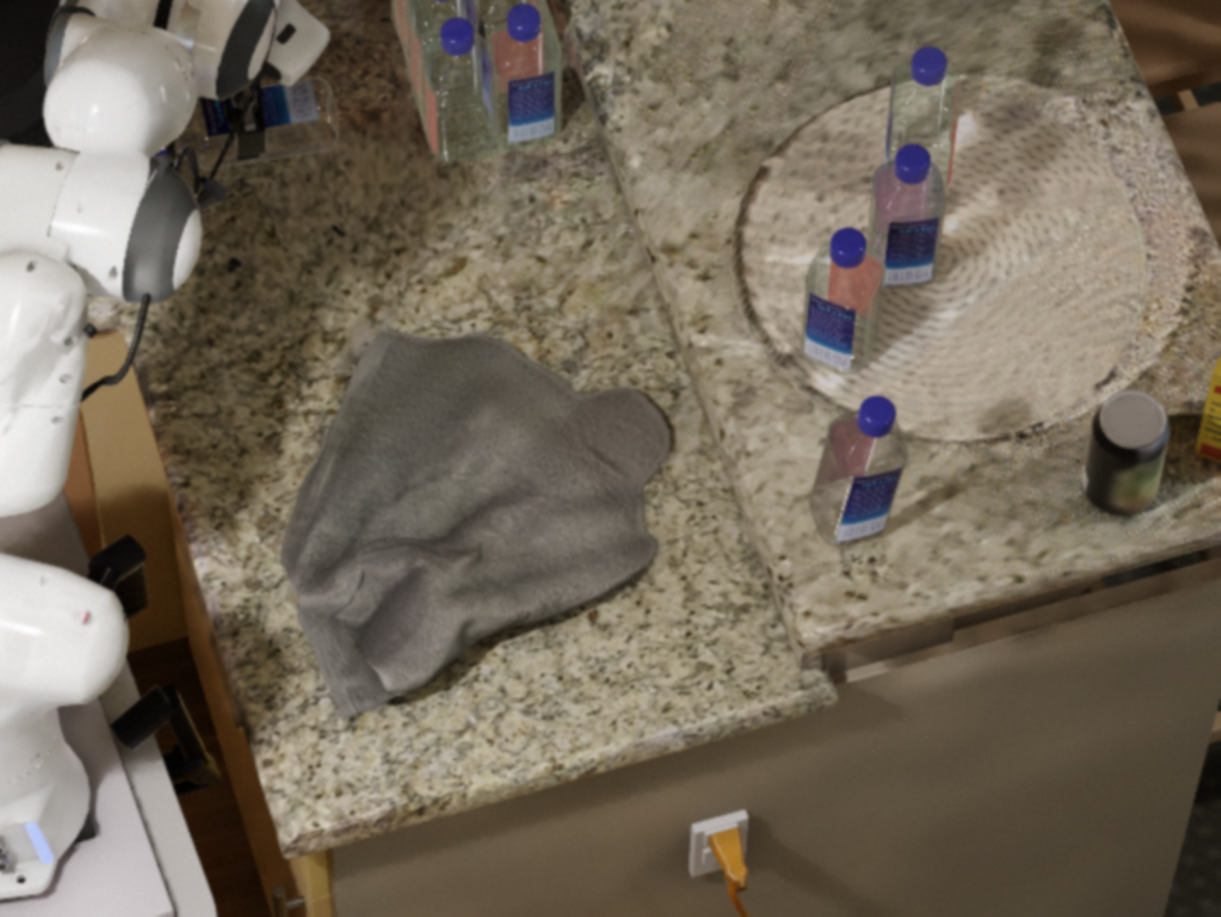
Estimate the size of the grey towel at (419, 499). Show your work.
Actual size ≈ 36.6 cm
Opposite edges: (283, 568), (636, 391)
Apparent size = sqrt((636 - 283)^2 + (568 - 391)^2) = 395 px
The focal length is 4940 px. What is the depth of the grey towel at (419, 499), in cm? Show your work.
Depth = focal length * actual size / apparent size = 4940 * 36.6 / 395 = 457.7 cm
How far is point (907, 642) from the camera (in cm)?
436.4
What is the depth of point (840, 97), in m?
4.504
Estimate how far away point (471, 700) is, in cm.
433.3
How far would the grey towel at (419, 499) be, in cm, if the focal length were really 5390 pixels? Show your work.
Depth = focal length * actual size / apparent size = 5390 * 36.6 / 395 = 499.4 cm
